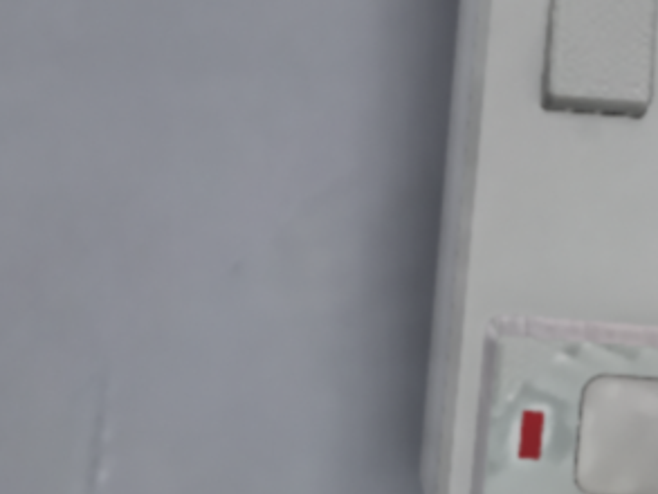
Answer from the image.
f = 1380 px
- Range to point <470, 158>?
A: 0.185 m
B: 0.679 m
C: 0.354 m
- A: 0.185 m
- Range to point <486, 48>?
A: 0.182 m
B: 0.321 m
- A: 0.182 m
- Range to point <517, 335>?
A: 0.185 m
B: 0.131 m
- A: 0.185 m
